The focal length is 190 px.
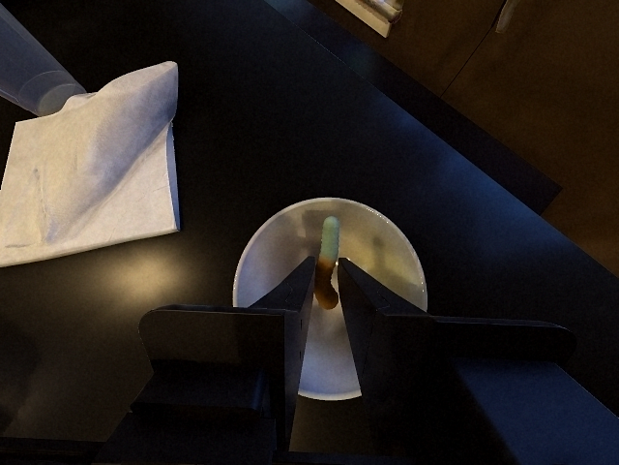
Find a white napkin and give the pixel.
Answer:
[104,196]

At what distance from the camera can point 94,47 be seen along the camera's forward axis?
0.257 metres

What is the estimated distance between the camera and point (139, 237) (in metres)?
0.182

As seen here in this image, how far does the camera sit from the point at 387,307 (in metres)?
0.061

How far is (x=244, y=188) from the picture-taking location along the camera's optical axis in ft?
0.663

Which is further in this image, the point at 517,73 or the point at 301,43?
the point at 517,73

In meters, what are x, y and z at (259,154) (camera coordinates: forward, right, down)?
(0.213, -0.055, -0.086)

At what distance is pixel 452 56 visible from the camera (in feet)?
2.055

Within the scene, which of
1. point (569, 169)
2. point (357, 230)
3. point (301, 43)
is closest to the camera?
point (357, 230)

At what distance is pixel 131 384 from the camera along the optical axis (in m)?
0.155

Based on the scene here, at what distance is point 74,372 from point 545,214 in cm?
120.0

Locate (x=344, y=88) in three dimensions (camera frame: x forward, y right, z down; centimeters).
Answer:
(23.9, 4.4, -17.7)

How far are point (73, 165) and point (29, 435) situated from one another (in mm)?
216

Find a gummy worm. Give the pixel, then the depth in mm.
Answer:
[331, 235], 101 mm

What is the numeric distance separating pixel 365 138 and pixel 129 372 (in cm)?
31.0

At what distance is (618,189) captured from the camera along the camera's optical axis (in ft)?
1.764

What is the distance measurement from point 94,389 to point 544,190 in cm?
90.9

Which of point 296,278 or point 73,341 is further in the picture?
point 73,341

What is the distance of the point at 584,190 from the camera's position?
1.935 ft
